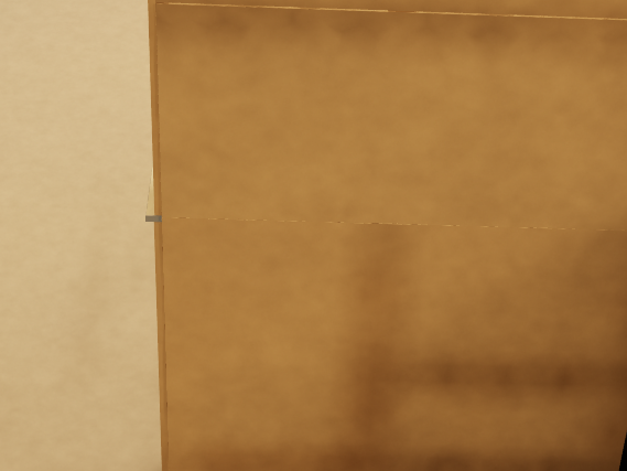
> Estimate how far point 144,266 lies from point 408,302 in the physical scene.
3.3 feet.
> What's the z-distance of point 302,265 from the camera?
7.0 feet.
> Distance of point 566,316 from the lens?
7.2 feet.
